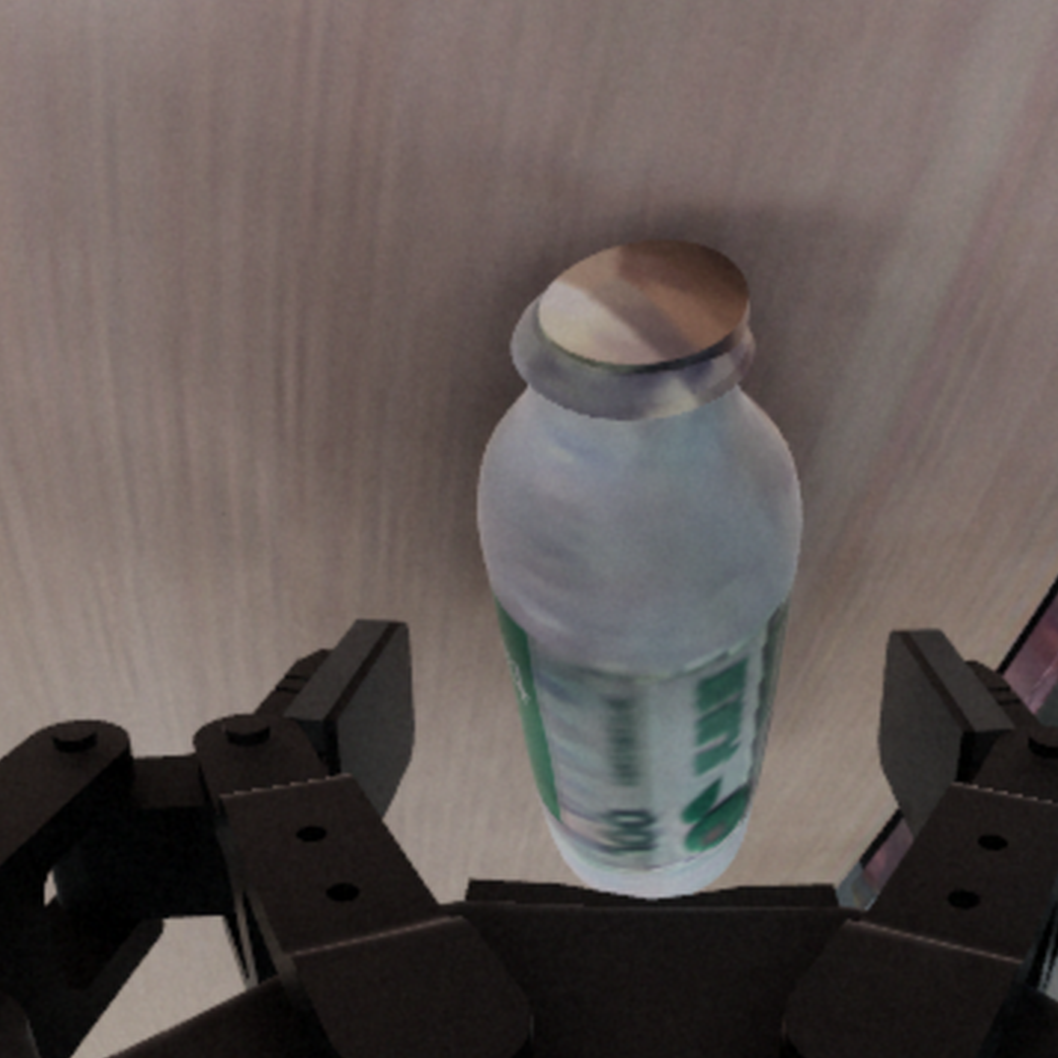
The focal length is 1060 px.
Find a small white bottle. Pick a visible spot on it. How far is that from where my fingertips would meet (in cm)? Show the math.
Where the fingertips would meet: at (647, 690), depth ≈ 14.9 cm
Small white bottle: at (629, 659), depth ≈ 12.3 cm
Forward = object depth − fingertip depth = 12.3 − 14.9 = -2.6 cm
Right of the fingertips ≈ -0.2 cm
Down from the fingertips ≈ -1.1 cm
Total distance = √(forward² + right² + down²) = √((-2.6)² + (-0.2)² + (-1.1)²) = 2.8 cm
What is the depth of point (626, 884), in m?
0.17
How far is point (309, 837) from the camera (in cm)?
7.8
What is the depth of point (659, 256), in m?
0.12
